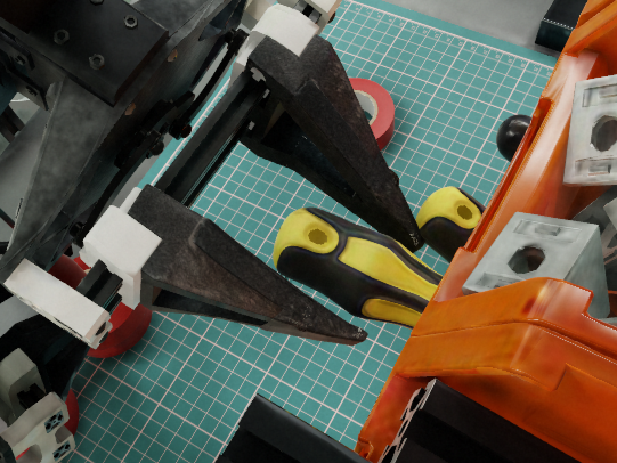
Operator: Going by depth from the camera, is the point at column 570, row 43 the nearer one relative to the point at column 302, row 196?
Robot: Yes.
Operator: Could you check which is nearer to the camera, the point at column 24, row 37 or the point at column 520, row 439?
Robot: point at column 520, row 439
Operator: Am I right that the point at column 316, row 3 is closer to the camera than the point at column 463, row 120, or not?
Robot: Yes.
Operator: How far does the point at column 202, row 144 lie from the point of view of this shot (m)? Digits only.
Robot: 0.22
